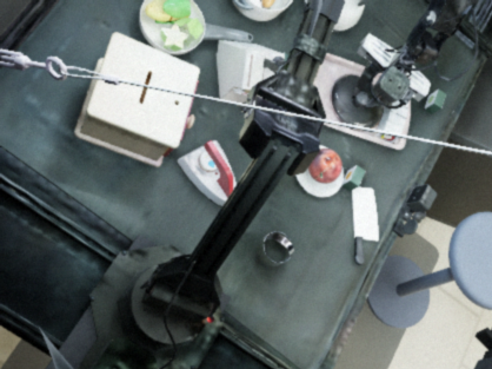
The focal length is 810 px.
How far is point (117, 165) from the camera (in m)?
1.332
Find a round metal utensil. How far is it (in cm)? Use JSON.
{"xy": [279, 237], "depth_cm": 135.8}
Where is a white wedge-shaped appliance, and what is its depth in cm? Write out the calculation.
Position in the image: (214, 169)
Endpoints: (195, 186), (229, 163)
Size in the image = √((229 − 195)² + (186 − 163)²) = 41 px
Actual size ≈ 7.1 cm
Distance from the camera = focal length × actual size ÷ size in the image = 810 × 7.1 ÷ 41 = 140.3 cm
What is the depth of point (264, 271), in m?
1.399
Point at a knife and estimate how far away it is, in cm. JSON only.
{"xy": [359, 196], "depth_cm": 151.9}
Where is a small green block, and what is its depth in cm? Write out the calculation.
Position in the image: (350, 184)
Endpoints: (347, 190), (359, 166)
Size in the image = √((359 − 347)² + (190 − 166)²) = 27 px
Actual size ≈ 5.2 cm
Distance from the camera = focal length × actual size ÷ size in the image = 810 × 5.2 ÷ 27 = 156.0 cm
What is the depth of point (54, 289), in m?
1.241
